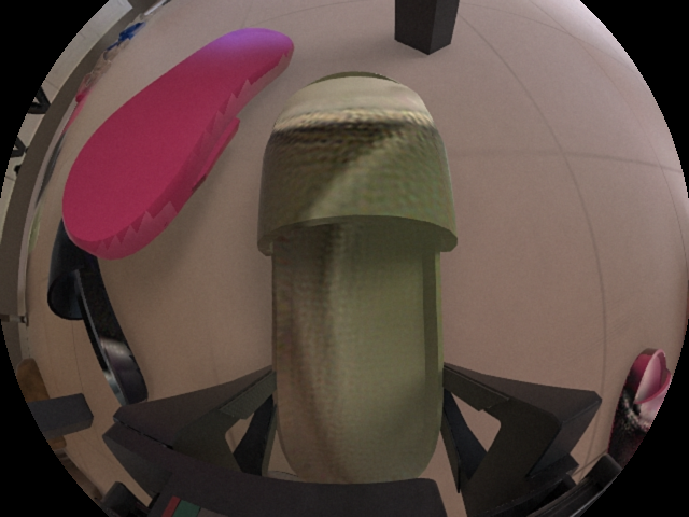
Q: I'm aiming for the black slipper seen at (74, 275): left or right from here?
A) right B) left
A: B
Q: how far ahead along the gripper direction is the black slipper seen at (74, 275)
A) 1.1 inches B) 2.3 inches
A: B
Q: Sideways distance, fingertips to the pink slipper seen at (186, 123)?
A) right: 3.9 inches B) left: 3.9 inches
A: B
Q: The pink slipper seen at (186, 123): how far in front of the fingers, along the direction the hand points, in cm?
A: 2.0 centimetres.
